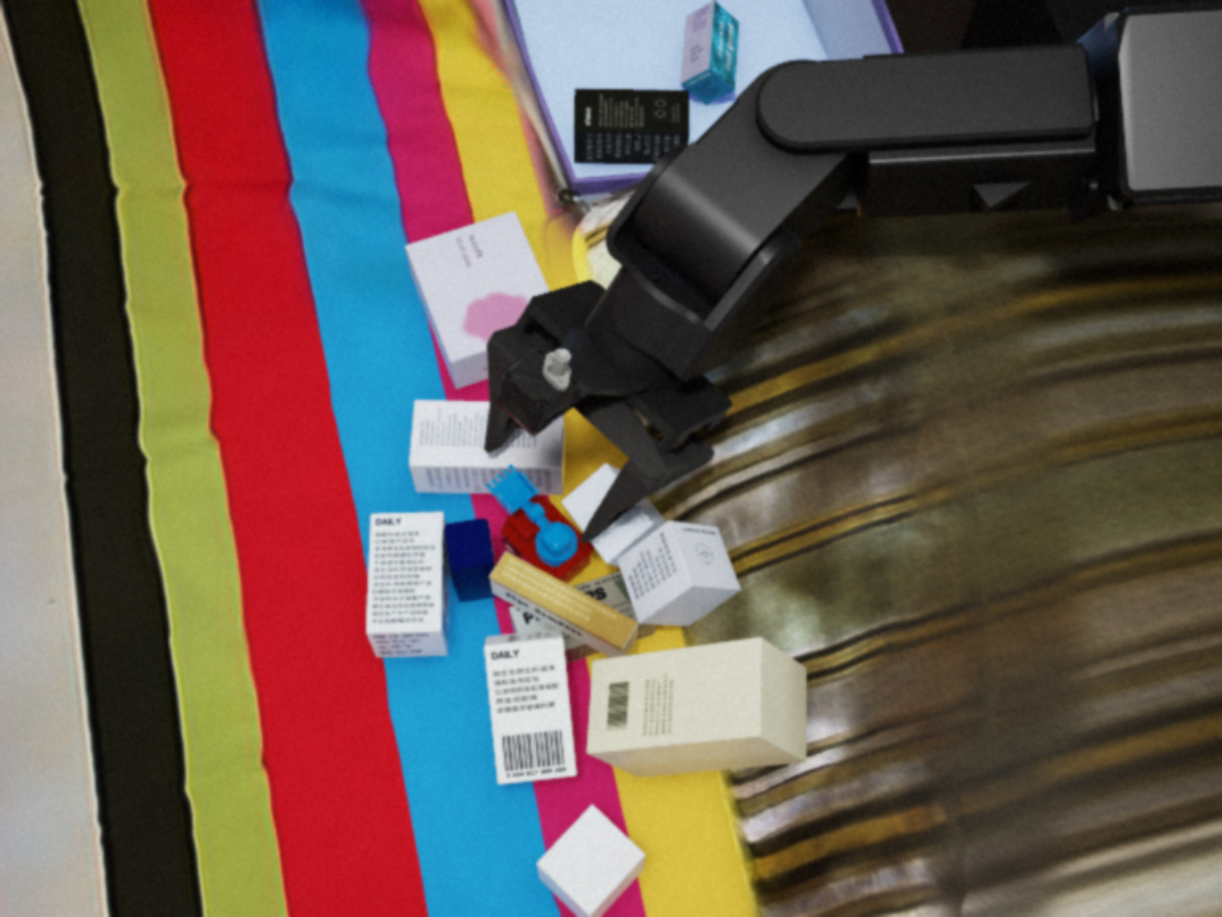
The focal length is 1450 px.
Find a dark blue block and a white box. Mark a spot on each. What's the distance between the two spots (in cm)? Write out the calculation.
Dark blue block: at (463, 565), depth ≈ 76.0 cm
White box: at (529, 661), depth ≈ 72.6 cm
Difference across the image ≈ 5.8 cm
Depth difference = 76.0 − 72.6 = 3.4 cm
Straight-line distance = √(difference across the image² + depth difference²) = √(5.8² + 3.4²) = 6.7 cm
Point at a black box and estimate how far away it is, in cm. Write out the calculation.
Position in the image: (630, 131)
Edges: (574, 126), (688, 126)
Span in the image = 688 − 574 = 114 px
True span ≈ 8.2 cm
Distance from the camera = focal length × true span / span in the image = 1450 × 8.2 / 114 = 104.3 cm
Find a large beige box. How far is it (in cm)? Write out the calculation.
Position in the image: (689, 728)
Edges: (589, 717), (806, 697)
Span in the image = √((806 − 589)² + (717 − 697)²) = 218 px
True span ≈ 10.9 cm
Distance from the camera = focal length × true span / span in the image = 1450 × 10.9 / 218 = 72.5 cm
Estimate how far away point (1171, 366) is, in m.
0.77
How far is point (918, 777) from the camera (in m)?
0.69
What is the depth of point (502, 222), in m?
0.88
